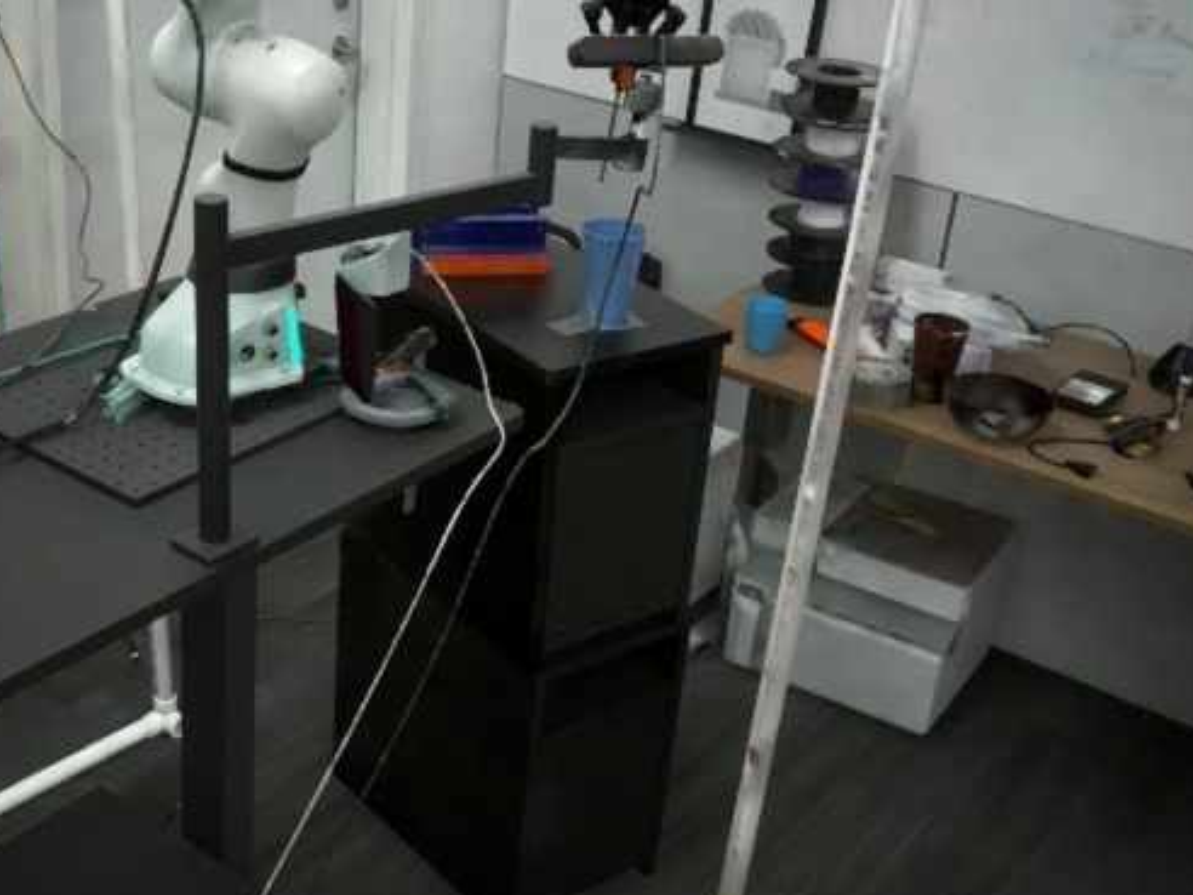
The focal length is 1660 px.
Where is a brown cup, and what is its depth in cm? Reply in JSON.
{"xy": [929, 362], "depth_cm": 267.3}
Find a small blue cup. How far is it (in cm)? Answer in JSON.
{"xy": [757, 326], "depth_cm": 283.4}
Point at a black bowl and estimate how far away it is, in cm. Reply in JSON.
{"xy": [1000, 398], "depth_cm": 269.8}
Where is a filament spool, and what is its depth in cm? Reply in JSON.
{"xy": [796, 243], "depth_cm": 308.9}
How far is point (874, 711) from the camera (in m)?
3.159
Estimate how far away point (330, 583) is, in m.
3.503
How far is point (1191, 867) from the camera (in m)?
2.836
